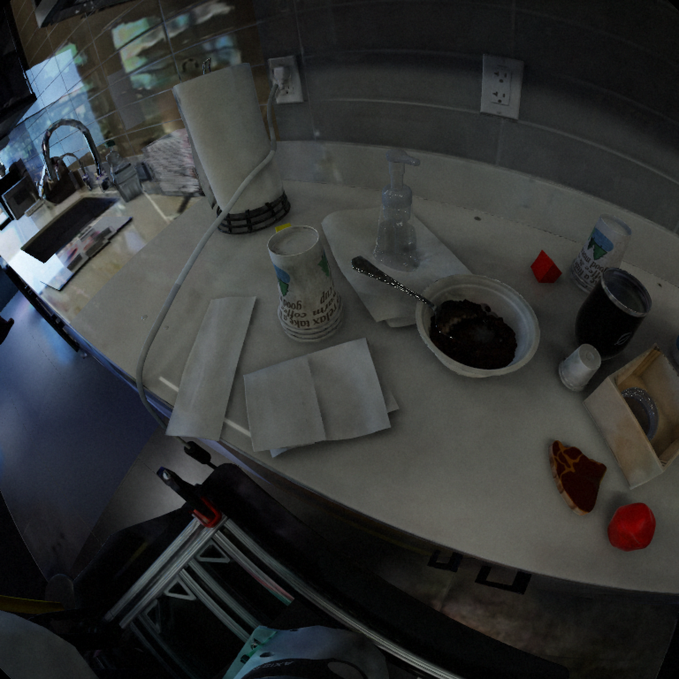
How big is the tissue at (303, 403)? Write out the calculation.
Actual size: about 16.6 cm
Opposite edges: (248, 419), (385, 380)
Size in pixels = sqrt((385 - 248)^2 + (419 - 380)^2) = 142 px
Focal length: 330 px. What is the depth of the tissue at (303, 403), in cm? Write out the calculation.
Depth = focal length * actual size / size in pixels = 330 * 16.6 / 142 = 38.6 cm
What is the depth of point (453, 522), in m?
0.278
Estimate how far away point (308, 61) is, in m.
0.493
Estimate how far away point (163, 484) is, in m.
1.150
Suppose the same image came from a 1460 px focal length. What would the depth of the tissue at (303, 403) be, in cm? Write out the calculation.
Depth = focal length * actual size / size in pixels = 1460 * 16.6 / 142 = 170.7 cm
